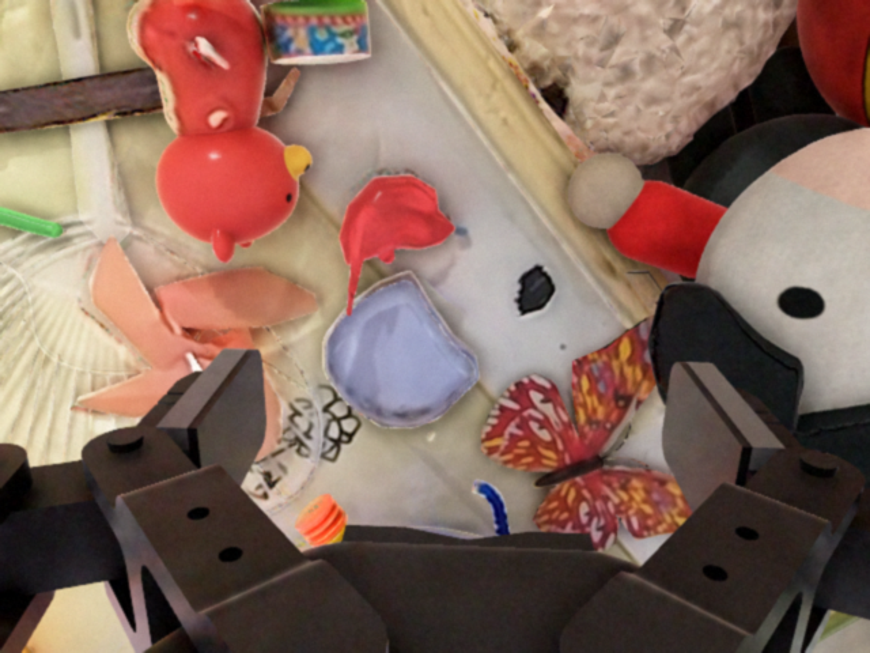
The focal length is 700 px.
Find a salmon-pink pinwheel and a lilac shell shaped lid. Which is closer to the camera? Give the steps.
Salmon-pink pinwheel: pixel (114, 272), depth ≈ 37.9 cm
Lilac shell shaped lid: pixel (418, 373), depth ≈ 41.9 cm
Comparison: 37.9 < 41.9
Answer: salmon-pink pinwheel
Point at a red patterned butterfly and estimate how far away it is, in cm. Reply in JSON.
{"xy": [606, 397], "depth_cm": 42.4}
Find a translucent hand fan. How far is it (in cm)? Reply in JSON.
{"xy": [91, 200], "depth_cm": 38.0}
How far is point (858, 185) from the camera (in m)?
0.287
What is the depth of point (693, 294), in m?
0.313
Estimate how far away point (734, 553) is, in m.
0.074
